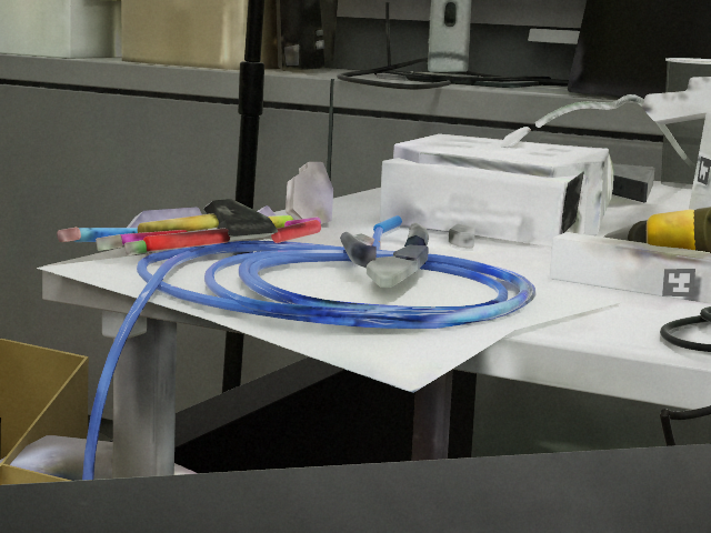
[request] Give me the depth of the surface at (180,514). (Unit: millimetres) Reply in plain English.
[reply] 388 mm from the camera.
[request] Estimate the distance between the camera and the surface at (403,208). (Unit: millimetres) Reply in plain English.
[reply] Estimated at 1069 mm.
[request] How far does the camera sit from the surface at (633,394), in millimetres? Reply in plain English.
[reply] Close to 693 mm.
